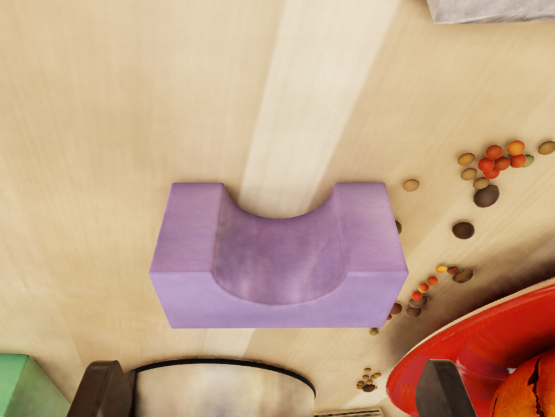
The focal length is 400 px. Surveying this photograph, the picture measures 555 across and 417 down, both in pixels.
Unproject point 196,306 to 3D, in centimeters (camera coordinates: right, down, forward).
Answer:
(-2.6, 3.1, 12.7)

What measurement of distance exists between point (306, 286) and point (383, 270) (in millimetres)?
28

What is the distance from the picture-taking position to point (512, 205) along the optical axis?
14.9cm

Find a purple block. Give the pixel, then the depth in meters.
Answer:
(280, 269), 0.137 meters

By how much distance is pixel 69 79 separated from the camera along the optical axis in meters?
0.108

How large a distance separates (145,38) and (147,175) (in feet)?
0.163

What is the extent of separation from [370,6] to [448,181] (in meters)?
0.070

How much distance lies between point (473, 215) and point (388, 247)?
0.055 meters

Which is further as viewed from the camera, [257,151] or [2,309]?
[2,309]

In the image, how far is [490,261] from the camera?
7.01 inches

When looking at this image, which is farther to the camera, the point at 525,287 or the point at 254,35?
the point at 525,287

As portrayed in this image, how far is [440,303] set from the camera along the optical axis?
0.208 metres

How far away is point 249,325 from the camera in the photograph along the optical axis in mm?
139

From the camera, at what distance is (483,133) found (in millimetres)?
123

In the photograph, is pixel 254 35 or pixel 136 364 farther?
pixel 136 364

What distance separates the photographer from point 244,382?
0.255 meters

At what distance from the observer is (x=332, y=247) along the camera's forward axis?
130 millimetres

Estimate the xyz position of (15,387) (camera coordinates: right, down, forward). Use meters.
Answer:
(-0.161, 0.110, 0.244)
